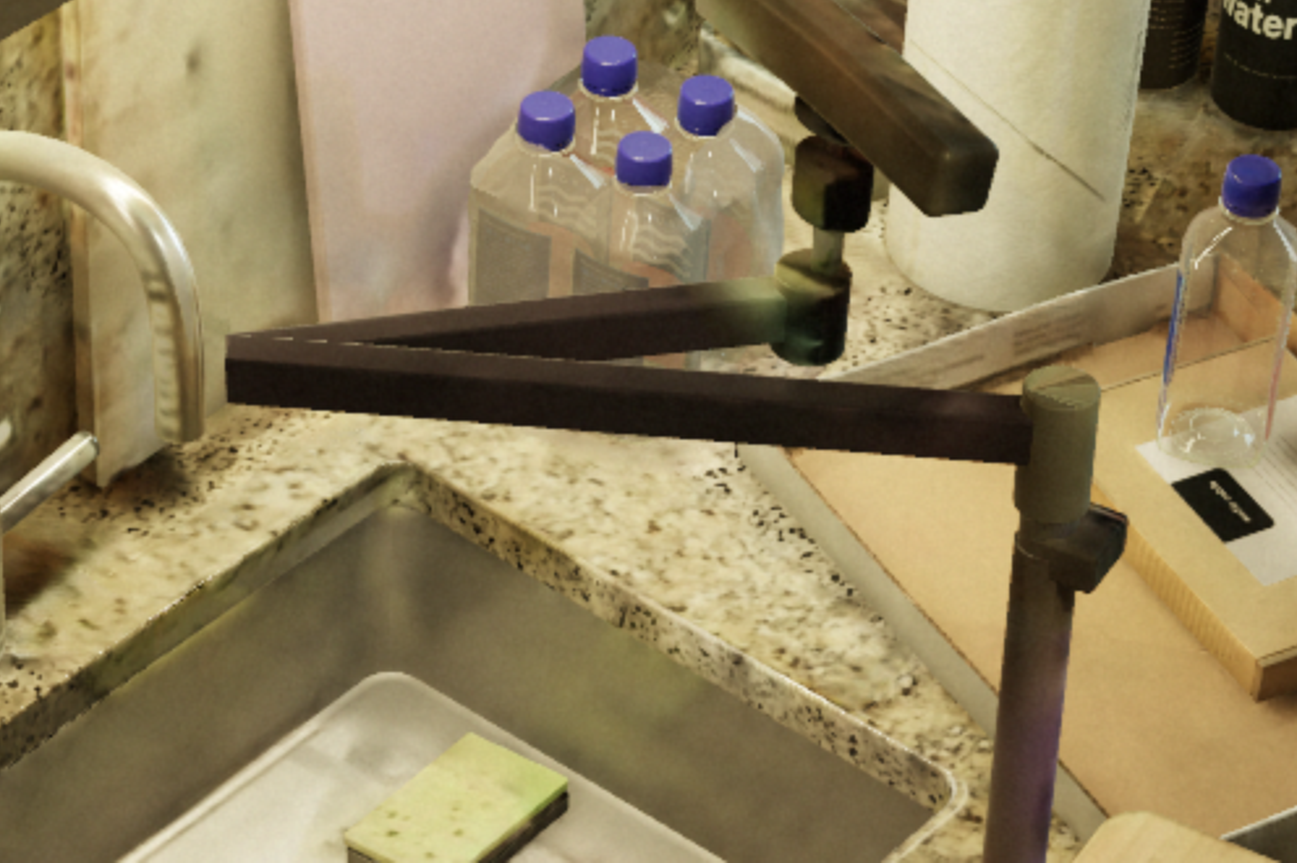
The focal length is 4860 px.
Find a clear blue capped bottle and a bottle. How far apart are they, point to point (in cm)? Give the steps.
Clear blue capped bottle: at (1261, 265), depth ≈ 255.1 cm
Bottle: at (550, 108), depth ≈ 259.4 cm
Offset across the image ≈ 38.4 cm
Depth offset = 259.4 − 255.1 = 4.3 cm
Total distance = √(offset across the image² + depth offset²) = √(38.4² + 4.3²) = 38.6 cm
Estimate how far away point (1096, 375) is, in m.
2.732
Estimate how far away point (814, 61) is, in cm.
191.0
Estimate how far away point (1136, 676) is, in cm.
253.3
